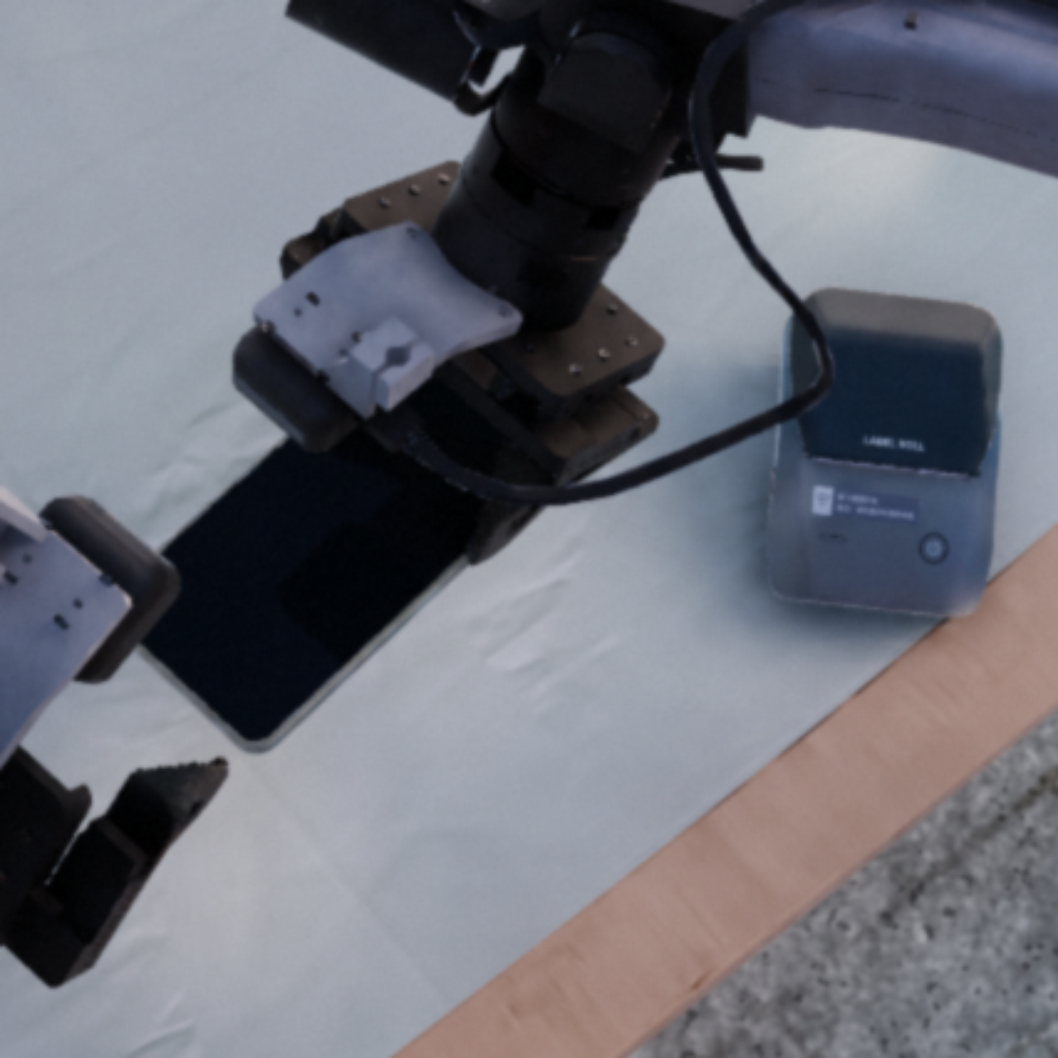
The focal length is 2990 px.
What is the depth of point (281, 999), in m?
1.077
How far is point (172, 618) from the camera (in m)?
1.016
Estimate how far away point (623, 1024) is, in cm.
109.5
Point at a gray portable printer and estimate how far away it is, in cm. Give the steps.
Pixel: (890, 462)
Edge pixels: (871, 609), (905, 295)
Size in pixels = sqrt((905 - 871)**2 + (609 - 295)**2) = 316 px
True size ~ 12.7 cm
Distance = focal length * true size / size in pixels = 2990 * 12.7 / 316 = 120.2 cm
